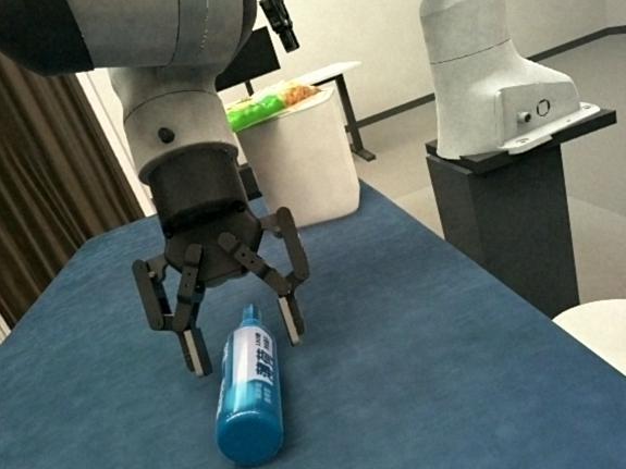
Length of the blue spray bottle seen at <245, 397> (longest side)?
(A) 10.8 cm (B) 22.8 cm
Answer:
(A) 10.8 cm
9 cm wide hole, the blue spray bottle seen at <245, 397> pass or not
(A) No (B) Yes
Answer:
(B) Yes
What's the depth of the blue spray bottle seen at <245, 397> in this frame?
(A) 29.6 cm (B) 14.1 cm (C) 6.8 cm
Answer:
(A) 29.6 cm
